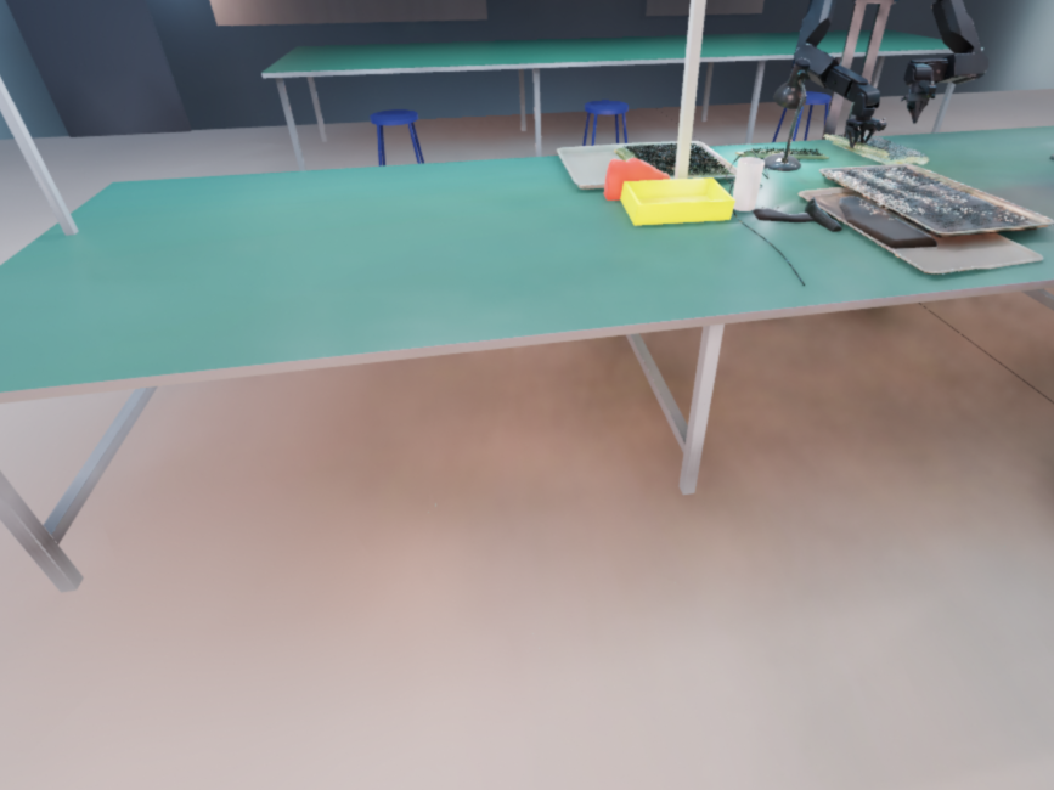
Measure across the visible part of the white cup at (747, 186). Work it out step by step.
True size ≈ 16.5 cm
Opposite edges: (743, 211), (752, 156)
Apparent size = sqrt((752 - 743)^2 + (211 - 156)^2) = 56 px
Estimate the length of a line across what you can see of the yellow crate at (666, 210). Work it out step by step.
True size ≈ 33.6 cm
Opposite edges: (622, 203), (734, 198)
Apparent size = sqrt((734 - 622)^2 + (203 - 198)^2) = 112 px
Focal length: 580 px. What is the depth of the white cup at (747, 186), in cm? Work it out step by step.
Distance from the camera = focal length * true size / apparent size = 580 * 16.5 / 56 = 170.9 cm
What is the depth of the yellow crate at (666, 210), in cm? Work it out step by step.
Distance from the camera = focal length * true size / apparent size = 580 * 33.6 / 112 = 174.0 cm
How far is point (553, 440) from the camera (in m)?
2.011
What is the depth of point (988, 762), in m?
1.218
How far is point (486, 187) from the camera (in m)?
1.983
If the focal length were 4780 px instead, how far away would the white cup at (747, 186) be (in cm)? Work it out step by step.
Distance from the camera = focal length * true size / apparent size = 4780 * 16.5 / 56 = 1408.4 cm
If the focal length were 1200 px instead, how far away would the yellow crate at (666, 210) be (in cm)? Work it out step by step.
Distance from the camera = focal length * true size / apparent size = 1200 * 33.6 / 112 = 360.0 cm
